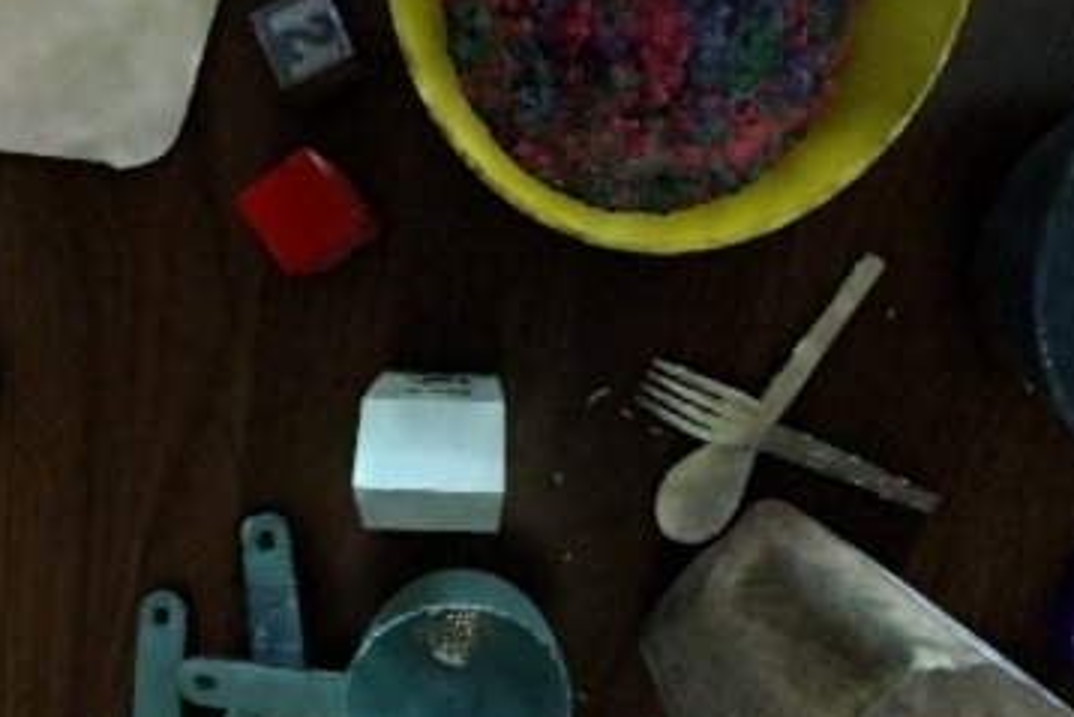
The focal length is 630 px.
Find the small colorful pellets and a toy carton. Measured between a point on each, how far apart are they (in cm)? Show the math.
Small colorful pellets: at (763, 100), depth ≈ 21.8 cm
Toy carton: at (430, 436), depth ≈ 21.7 cm
Gap across the image ≈ 16.4 cm
Depth gap = 21.8 − 21.7 = 0.1 cm
Distance = √(gap across the image² + depth gap²) = √(16.4² + 0.1²) = 16.4 cm
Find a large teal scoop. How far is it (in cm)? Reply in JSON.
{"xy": [487, 649], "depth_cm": 30.5}
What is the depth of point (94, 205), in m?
0.260
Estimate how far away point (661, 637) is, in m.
0.281
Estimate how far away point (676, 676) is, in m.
0.258
